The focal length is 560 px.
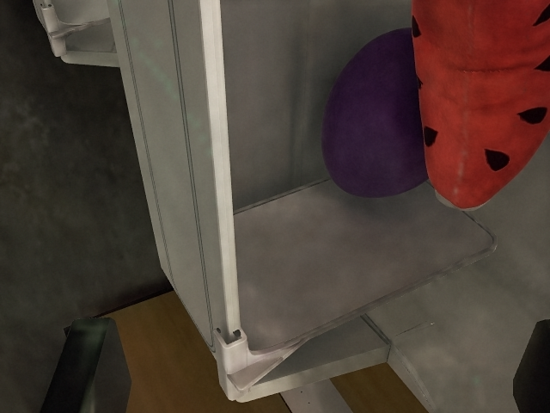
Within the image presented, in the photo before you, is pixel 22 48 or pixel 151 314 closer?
pixel 22 48

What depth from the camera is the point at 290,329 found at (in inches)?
9.05

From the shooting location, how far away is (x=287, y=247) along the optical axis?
26.2cm

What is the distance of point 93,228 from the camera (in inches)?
54.99

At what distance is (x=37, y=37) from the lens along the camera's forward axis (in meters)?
1.050

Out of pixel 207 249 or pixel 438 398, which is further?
pixel 438 398

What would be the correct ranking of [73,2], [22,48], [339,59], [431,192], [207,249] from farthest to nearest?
[22,48]
[73,2]
[431,192]
[339,59]
[207,249]

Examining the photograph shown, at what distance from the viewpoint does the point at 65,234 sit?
1365 millimetres

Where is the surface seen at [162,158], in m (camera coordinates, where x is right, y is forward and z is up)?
(-0.041, 0.208, 0.018)

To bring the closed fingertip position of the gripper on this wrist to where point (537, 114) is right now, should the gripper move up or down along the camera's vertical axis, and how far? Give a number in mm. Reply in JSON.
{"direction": "up", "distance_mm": 53}

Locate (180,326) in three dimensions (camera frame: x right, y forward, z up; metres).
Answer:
(-0.242, 1.447, -0.308)

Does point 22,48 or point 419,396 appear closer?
point 419,396

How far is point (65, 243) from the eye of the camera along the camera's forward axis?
1.381 m

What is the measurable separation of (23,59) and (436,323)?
1.003 meters

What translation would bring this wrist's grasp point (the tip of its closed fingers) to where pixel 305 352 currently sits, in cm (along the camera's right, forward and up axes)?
(0.6, 15.7, -4.8)

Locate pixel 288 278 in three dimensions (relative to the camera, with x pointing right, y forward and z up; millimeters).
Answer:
(6, 249, -32)

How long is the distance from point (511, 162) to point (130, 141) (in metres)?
1.174

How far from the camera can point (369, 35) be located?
0.877ft

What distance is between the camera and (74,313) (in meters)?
1.547

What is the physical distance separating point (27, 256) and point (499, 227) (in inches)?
49.83

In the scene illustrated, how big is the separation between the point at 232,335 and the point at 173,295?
4.434ft

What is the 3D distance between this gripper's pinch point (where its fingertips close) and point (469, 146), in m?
0.120

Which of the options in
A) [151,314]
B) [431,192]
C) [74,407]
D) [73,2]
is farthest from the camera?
[151,314]

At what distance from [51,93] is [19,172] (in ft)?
0.642

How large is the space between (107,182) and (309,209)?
3.720 feet

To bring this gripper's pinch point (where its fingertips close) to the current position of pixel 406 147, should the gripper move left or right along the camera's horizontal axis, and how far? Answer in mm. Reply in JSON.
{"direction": "right", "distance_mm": 46}

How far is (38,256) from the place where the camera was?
1.365 meters
